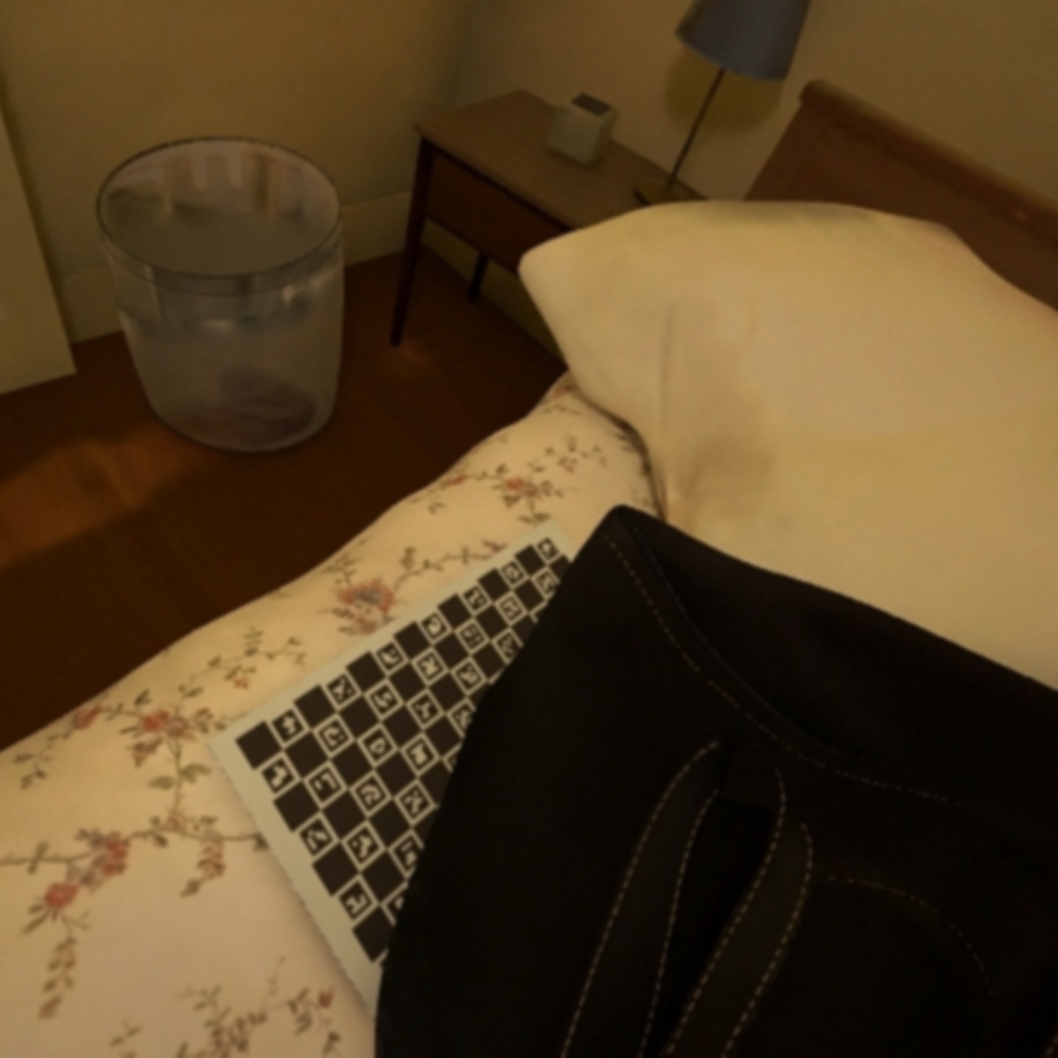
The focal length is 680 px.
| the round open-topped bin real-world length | 63.5cm |
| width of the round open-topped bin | 41.7cm |
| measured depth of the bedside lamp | 113.1cm |
